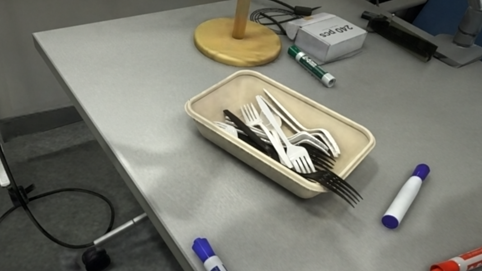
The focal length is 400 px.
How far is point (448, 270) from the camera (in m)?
0.420
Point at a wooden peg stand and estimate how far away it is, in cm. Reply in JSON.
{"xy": [234, 33], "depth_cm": 73.0}
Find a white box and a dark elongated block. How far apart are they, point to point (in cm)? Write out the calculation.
White box: at (334, 39), depth ≈ 73.1 cm
Dark elongated block: at (409, 43), depth ≈ 78.6 cm
Offset in the image plane ≈ 16.7 cm
Depth offset = 78.6 − 73.1 = 5.5 cm
Total distance = √(offset in the image plane² + depth offset²) = √(16.7² + 5.5²) = 17.6 cm
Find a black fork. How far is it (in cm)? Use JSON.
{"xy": [330, 175], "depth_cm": 44.7}
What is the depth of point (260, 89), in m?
0.595
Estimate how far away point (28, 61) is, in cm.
130.4
